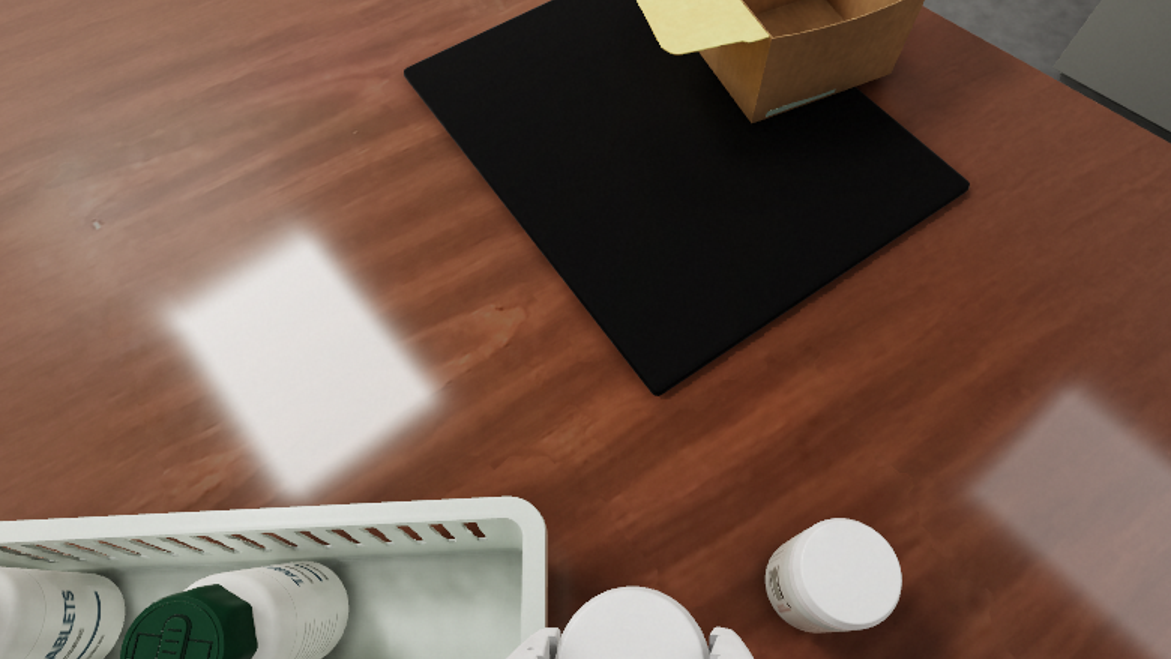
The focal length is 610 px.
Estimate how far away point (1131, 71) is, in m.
1.34
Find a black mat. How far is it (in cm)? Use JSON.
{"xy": [611, 159], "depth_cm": 38.0}
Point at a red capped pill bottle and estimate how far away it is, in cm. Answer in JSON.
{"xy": [47, 608], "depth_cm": 23.9}
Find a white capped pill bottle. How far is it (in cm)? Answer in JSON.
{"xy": [817, 572], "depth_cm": 23.0}
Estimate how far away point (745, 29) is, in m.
0.34
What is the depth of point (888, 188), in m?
0.37
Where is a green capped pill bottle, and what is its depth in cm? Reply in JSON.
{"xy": [317, 611], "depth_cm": 24.7}
